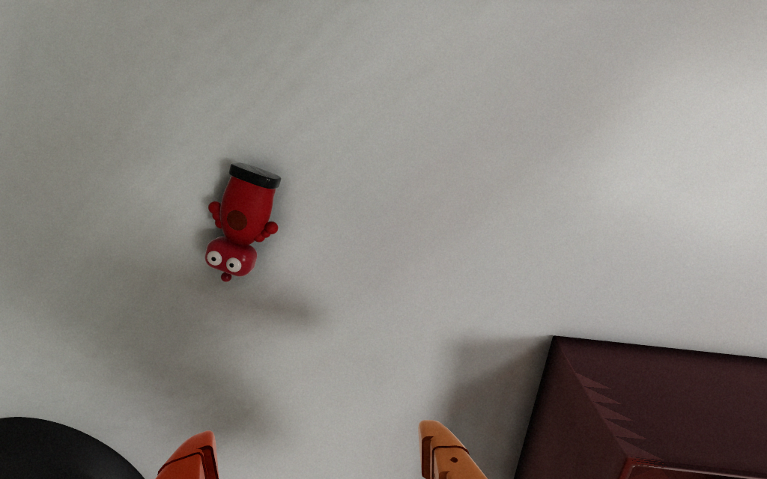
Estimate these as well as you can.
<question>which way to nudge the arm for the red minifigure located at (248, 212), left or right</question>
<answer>Left, that's it.</answer>
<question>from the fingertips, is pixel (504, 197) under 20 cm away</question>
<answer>Yes.</answer>
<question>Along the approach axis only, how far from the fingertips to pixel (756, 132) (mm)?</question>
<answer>39 mm from the fingertips.</answer>
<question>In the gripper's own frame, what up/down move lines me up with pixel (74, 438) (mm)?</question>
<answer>The up/down move of the end effector in its own frame that lines it up with pixel (74, 438) is 69 mm down.</answer>
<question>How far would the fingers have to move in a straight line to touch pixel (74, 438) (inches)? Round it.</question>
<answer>7 in in a straight line.</answer>
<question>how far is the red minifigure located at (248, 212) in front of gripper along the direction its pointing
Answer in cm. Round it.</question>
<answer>4 cm ahead.</answer>
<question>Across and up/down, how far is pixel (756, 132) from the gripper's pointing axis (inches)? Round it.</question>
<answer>To line the gripper up with pixel (756, 132) in its own frame, it should move 5 in to the right and 3 in up.</answer>
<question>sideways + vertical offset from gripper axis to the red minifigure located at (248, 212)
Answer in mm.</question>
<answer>Shift 43 mm to the left and 52 mm up.</answer>
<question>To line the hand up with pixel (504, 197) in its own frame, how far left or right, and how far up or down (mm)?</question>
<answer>Aligning the claw with pixel (504, 197) in the gripper's frame takes 47 mm to the right and 56 mm up.</answer>
